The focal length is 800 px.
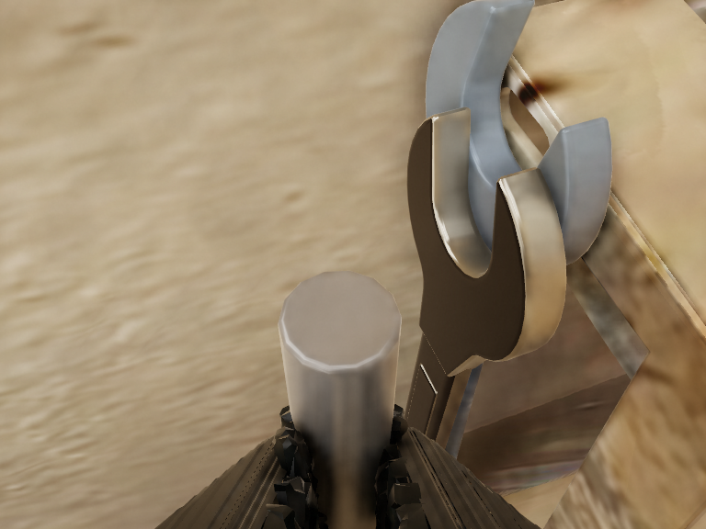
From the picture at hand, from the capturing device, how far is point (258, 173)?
4.74 inches

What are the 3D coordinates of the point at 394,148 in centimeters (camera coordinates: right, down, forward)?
(0.7, -1.8, 12.7)

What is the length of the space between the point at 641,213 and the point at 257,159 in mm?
55

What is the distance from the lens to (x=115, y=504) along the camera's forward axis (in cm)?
18.1

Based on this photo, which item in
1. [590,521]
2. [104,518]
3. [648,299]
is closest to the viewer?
[648,299]

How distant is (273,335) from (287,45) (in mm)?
66

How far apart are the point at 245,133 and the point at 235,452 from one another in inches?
3.79

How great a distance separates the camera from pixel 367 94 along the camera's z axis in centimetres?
11.5

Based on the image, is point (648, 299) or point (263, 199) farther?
point (263, 199)

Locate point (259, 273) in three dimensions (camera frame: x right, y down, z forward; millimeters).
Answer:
(-16, 2, 139)

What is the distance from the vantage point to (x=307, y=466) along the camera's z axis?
0.216ft

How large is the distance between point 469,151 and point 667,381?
0.037m

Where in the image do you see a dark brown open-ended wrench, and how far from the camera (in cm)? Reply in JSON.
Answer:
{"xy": [520, 284], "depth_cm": 9.0}

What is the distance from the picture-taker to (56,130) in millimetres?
101

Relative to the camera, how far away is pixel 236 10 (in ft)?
0.319

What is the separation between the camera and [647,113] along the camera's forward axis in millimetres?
99

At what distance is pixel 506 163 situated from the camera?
0.105m

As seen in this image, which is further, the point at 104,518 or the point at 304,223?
the point at 104,518
